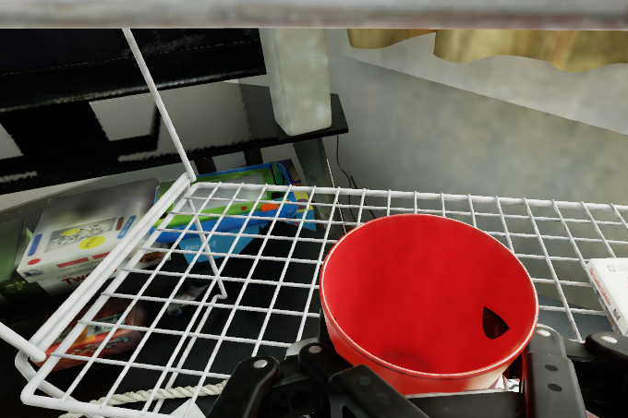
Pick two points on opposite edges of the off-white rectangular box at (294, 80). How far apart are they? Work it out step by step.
Real size ≈ 11.8 cm
Endpoints: (268, 82), (328, 78)
Size in the image = √((328 - 268)² + (82 - 78)²) = 60 px
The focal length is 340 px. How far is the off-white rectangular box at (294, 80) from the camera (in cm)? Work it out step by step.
Depth = focal length × real size / size in the image = 340 × 11.8 / 60 = 66.9 cm
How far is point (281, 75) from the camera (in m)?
0.599
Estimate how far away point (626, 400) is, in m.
0.115
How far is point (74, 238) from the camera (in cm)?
73.6
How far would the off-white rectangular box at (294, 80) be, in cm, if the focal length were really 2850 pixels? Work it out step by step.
Depth = focal length × real size / size in the image = 2850 × 11.8 / 60 = 560.5 cm
